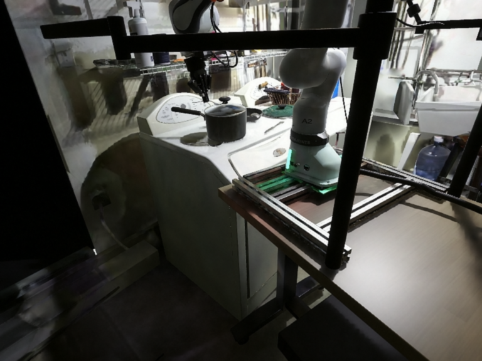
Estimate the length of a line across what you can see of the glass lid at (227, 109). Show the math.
Real size ≈ 18.8 cm
Opposite edges: (204, 112), (245, 107)
Size in pixels = sqrt((245 - 204)^2 + (112 - 107)^2) = 41 px
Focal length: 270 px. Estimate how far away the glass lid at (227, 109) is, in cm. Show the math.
Depth = focal length * real size / size in pixels = 270 * 18.8 / 41 = 123.8 cm
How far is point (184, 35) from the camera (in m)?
0.42
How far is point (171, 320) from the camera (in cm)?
143.7
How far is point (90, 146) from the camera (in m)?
1.43
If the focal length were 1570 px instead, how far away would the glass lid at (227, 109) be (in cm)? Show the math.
Depth = focal length * real size / size in pixels = 1570 * 18.8 / 41 = 719.9 cm
